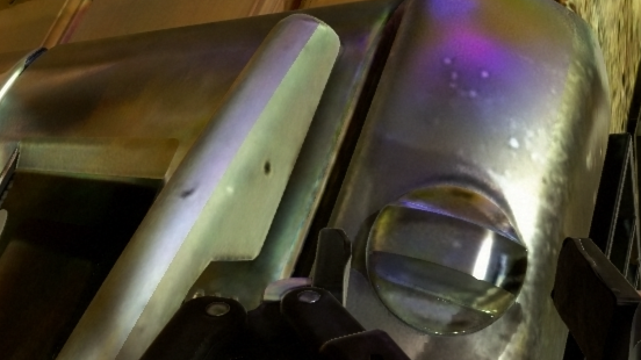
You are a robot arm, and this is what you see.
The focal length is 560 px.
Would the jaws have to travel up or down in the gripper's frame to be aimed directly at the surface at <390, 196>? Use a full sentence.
To aim directly at the surface at <390, 196>, the end effector must shift, in its own frame, up.
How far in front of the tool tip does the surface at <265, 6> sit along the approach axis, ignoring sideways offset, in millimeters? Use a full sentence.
The fingertips would draw level with the surface at <265, 6> after a forward move of 297 mm.
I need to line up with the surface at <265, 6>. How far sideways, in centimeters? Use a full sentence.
The left/right displacement of the surface at <265, 6> relative to the tool tip is 9.5 cm to the left.
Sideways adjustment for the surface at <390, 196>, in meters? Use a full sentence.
Seen from the wrist camera, the surface at <390, 196> is offset from the fingertips by 0.016 m to the left.
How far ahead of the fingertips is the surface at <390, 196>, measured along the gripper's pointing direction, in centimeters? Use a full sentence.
The gripper's remaining advance to be level with the surface at <390, 196> is 2.3 cm.
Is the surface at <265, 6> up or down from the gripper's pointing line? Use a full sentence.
For pointing at the surface at <265, 6>, the required vertical shift in gripper coordinates is up.
